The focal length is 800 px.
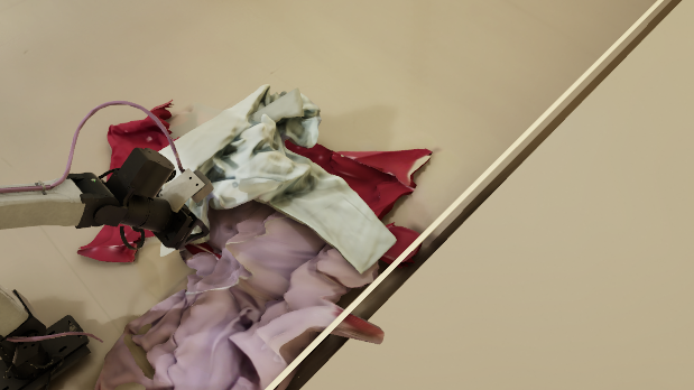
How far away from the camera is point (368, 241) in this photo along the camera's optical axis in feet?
4.757

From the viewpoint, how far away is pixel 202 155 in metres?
1.469

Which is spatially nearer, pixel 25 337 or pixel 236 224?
pixel 25 337

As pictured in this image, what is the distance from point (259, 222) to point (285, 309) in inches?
7.16

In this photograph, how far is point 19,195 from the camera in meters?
1.103

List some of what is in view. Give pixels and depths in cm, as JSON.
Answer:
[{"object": "pale green shirt", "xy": [334, 212], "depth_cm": 146.1}]

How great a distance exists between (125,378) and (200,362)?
13.3 centimetres

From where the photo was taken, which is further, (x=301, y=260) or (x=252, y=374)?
(x=301, y=260)

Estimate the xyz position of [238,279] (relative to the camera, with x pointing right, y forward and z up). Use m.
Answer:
(-0.194, 1.427, -0.151)

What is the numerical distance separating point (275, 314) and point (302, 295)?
0.186 feet

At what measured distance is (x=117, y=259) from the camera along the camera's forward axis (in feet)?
4.943

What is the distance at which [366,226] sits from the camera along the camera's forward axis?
1458 mm

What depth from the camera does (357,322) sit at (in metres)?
1.397

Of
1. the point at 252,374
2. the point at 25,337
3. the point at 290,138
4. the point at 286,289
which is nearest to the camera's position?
the point at 25,337

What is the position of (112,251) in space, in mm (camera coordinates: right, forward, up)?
(-445, 1513, -108)

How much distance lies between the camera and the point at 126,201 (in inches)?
48.67

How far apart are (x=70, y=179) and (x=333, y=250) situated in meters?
0.479

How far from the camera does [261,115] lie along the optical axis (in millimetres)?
1548
